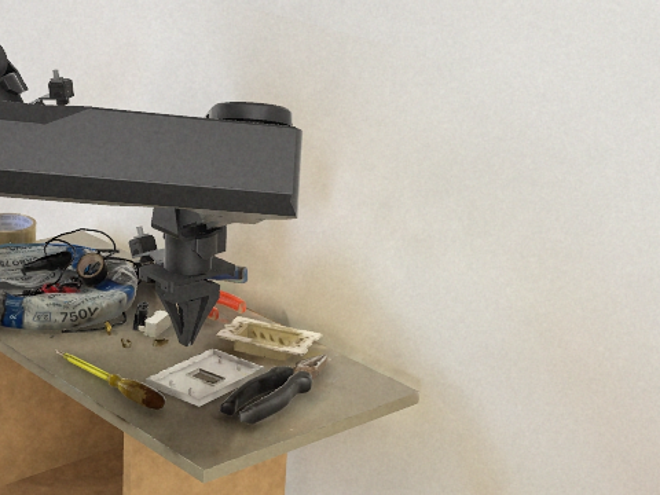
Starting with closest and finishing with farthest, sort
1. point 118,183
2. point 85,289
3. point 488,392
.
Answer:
point 118,183 → point 488,392 → point 85,289

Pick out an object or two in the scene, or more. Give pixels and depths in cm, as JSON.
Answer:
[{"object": "black handled pliers", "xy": [297, 381], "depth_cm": 168.4}, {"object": "black electrical tape roll", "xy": [80, 271], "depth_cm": 194.1}, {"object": "white socket module housing", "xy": [161, 322], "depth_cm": 184.1}, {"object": "white cover plate", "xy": [204, 362], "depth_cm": 176.1}, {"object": "yellow screwdriver", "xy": [154, 398], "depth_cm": 161.5}]

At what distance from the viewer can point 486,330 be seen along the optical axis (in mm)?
1660

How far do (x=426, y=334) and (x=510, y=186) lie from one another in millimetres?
240

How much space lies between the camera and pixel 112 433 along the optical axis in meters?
2.191

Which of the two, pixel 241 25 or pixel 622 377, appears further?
pixel 241 25

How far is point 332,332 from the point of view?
6.121 ft

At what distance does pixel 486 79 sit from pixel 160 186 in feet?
1.458

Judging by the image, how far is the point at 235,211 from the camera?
1359mm

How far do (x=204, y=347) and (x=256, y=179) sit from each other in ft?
1.684

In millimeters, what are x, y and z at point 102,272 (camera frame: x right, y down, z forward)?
(-309, 35, 1934)

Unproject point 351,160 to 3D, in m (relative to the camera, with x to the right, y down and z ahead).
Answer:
(0.026, -0.109, 1.777)

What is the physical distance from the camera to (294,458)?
196.6 centimetres

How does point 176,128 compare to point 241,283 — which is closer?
point 176,128

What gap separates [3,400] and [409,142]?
73.7cm

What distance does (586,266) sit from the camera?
1533mm

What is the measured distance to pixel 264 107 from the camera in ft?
4.454

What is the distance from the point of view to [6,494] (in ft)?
6.716
